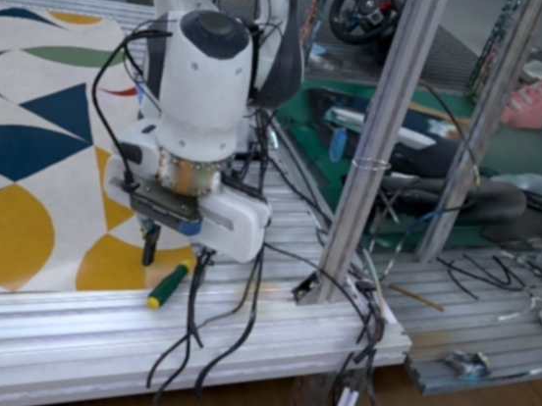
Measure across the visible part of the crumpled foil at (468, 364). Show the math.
True span: about 6.5 cm
Opposite edges: (444, 361), (490, 367)
Span in pixels = sqrt((490 - 444)^2 + (367 - 361)^2) = 46 px
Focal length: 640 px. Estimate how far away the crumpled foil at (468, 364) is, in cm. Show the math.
Distance from the camera = focal length * true span / span in pixels = 640 * 6.5 / 46 = 90.4 cm
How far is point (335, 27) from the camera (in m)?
1.818
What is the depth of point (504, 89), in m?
0.946
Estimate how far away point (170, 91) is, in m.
0.634
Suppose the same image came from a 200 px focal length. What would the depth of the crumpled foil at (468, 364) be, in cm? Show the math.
Distance from the camera = focal length * true span / span in pixels = 200 * 6.5 / 46 = 28.3 cm
